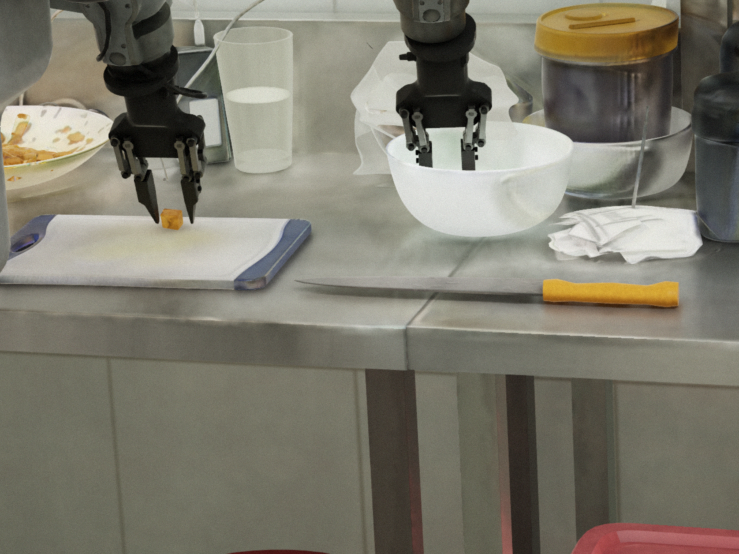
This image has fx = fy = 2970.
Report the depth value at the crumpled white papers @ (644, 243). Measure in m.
2.83 m

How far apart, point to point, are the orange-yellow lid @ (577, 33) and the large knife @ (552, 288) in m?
0.37 m

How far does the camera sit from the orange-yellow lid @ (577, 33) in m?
2.97 m

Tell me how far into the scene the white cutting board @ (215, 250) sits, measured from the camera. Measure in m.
2.89 m

